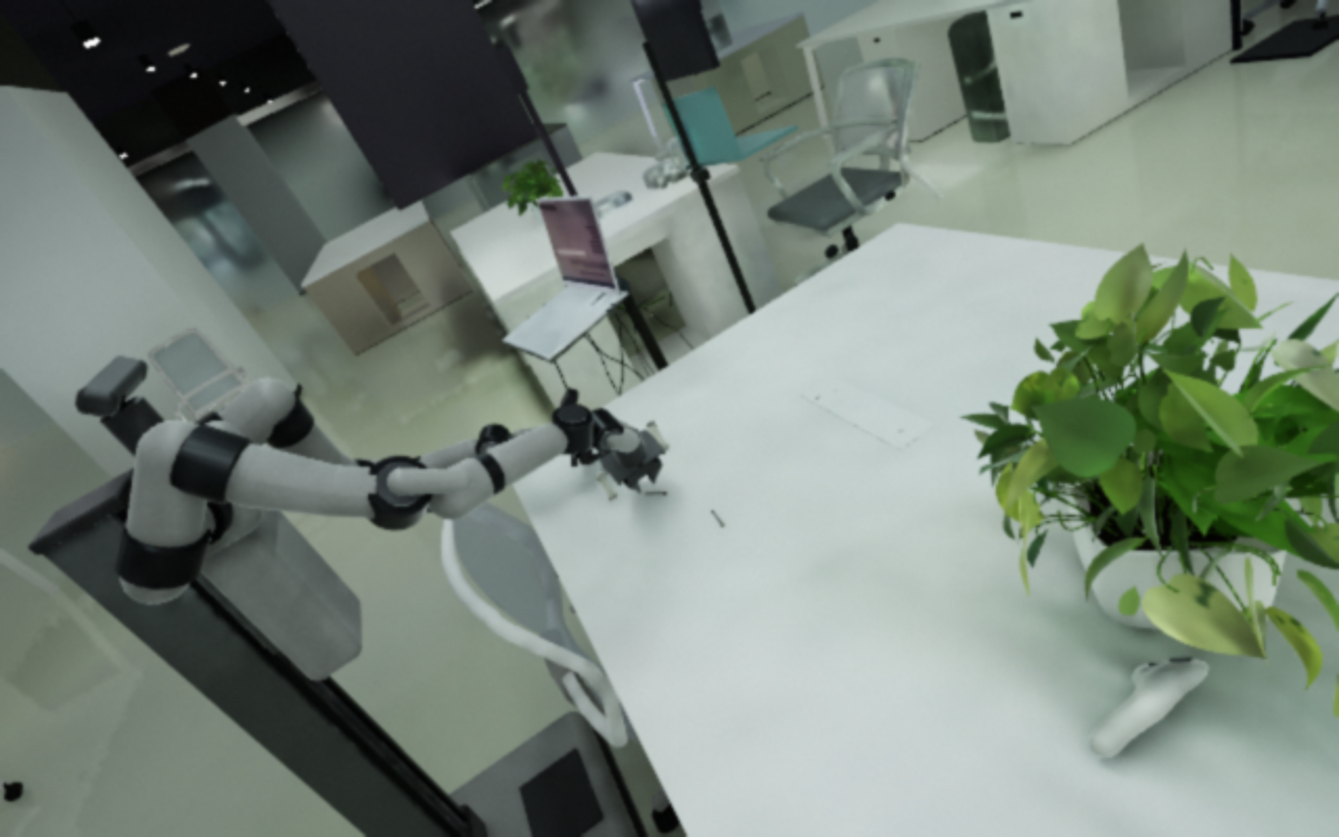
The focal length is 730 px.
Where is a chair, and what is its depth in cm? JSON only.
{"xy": [844, 187], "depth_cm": 285.1}
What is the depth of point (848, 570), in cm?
100.1
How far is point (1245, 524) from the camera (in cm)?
62.4
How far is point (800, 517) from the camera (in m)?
1.13
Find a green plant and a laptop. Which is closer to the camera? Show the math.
Green plant: at (1216, 536), depth ≈ 68.8 cm
Laptop: at (582, 317), depth ≈ 178.8 cm
Comparison: 68.8 < 178.8
Answer: green plant
